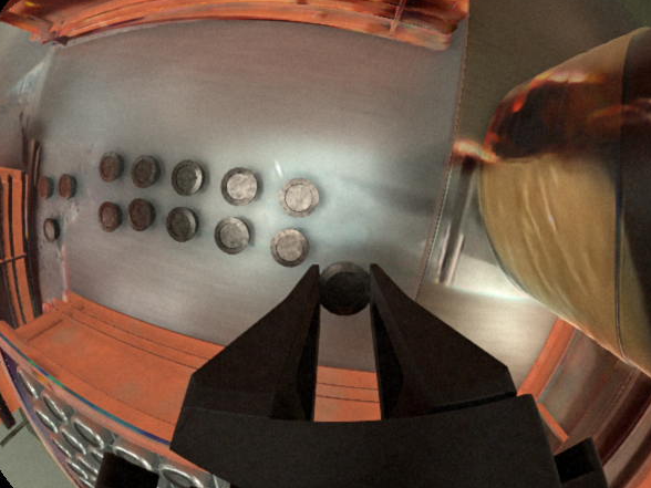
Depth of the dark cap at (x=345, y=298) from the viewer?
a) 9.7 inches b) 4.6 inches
b) 4.6 inches
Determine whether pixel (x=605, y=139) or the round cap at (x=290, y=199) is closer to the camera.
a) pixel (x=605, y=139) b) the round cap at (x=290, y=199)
a) pixel (x=605, y=139)
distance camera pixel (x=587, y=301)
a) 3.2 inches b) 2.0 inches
a) 3.2 inches
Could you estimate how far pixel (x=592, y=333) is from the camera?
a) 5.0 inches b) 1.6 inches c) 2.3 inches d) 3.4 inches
d) 3.4 inches
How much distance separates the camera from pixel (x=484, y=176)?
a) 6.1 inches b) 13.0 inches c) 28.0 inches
a) 6.1 inches
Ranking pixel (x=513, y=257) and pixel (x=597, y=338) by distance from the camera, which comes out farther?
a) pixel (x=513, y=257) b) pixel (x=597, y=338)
a) pixel (x=513, y=257)
